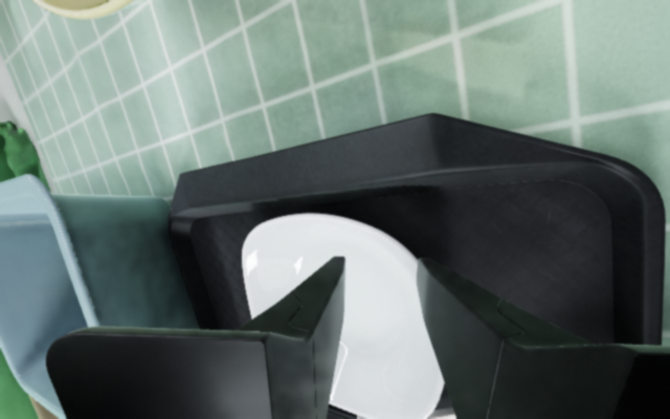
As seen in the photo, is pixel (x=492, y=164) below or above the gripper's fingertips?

above

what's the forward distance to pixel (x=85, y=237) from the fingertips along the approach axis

0.073 metres

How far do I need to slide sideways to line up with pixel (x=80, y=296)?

0.178 metres to the left

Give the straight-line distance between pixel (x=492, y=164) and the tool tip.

0.059 metres

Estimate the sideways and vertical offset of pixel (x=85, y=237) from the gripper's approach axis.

0.185 metres to the left, then 0.024 metres down

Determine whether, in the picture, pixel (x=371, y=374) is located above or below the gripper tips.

below

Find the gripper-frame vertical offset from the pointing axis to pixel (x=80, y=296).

0.055 metres down

